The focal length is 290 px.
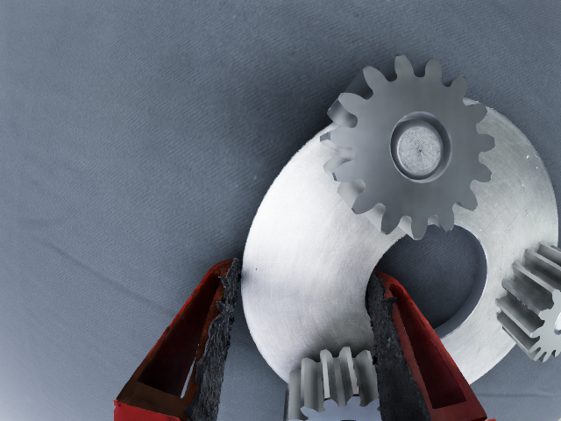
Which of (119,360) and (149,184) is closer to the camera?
(149,184)

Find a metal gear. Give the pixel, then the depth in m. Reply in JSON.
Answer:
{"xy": [365, 112], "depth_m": 0.056}

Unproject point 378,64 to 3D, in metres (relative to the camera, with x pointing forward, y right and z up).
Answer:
(0.085, 0.033, 0.049)

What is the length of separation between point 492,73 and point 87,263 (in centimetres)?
18.7

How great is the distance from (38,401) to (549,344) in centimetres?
34.6

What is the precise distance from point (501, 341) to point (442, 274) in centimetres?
5.3

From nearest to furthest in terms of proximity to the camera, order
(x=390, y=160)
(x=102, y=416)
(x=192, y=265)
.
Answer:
(x=390, y=160) → (x=192, y=265) → (x=102, y=416)

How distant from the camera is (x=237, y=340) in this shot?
0.11 metres

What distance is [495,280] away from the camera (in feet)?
0.29

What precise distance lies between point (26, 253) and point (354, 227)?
0.534ft

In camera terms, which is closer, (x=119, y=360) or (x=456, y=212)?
(x=456, y=212)

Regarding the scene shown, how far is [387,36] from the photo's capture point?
8.2cm

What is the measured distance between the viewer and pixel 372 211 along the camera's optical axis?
0.228 ft

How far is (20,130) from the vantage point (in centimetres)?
9.7

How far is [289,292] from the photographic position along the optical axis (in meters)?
0.10

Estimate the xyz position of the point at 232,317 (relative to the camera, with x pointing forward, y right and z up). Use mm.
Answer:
(83, -14, -32)

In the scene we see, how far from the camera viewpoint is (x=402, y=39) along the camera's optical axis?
82 mm

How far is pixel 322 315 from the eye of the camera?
9.7 cm
